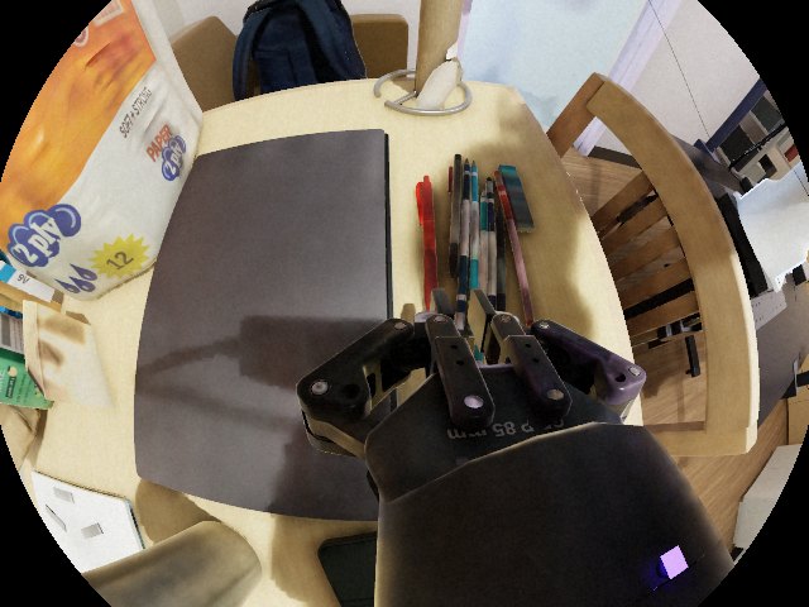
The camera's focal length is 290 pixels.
[request] fingertips to the chair located at (x=679, y=177), full move in tool frame pls
[reply] 268 mm right, 116 mm up, 76 mm forward
[request] Quick check: fingertips to the light blue white pencil located at (x=475, y=215), along the approach axis, how far?
[reply] 99 mm
[request] How far forward along the gripper's pointing direction does the red pen located at (x=427, y=201) sit relative to the gripper's fingertips?
[reply] 102 mm
[request] Report the horizontal and vertical correction that brings the gripper in line with the red pen located at (x=427, y=201).
[reply] 11 mm left, 52 mm up
[request] Is the light blue white pencil located at (x=475, y=215) leftwards compared to the claw?
[reply] no
